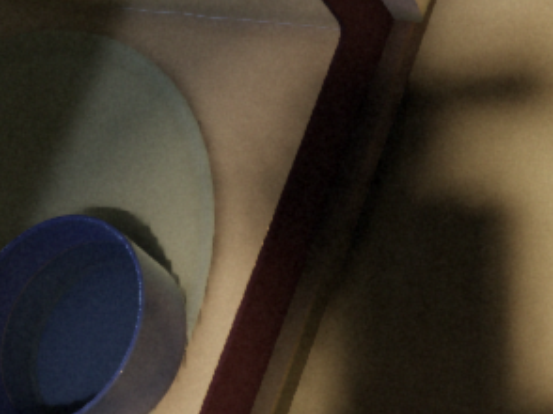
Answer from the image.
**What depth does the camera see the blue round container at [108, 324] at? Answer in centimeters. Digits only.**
50.5

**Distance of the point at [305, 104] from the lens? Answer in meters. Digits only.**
0.543

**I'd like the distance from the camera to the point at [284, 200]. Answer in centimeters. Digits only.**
52.5

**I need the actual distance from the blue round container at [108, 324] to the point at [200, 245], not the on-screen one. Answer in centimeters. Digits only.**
6.3

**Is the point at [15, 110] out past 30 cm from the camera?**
yes

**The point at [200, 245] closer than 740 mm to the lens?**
yes

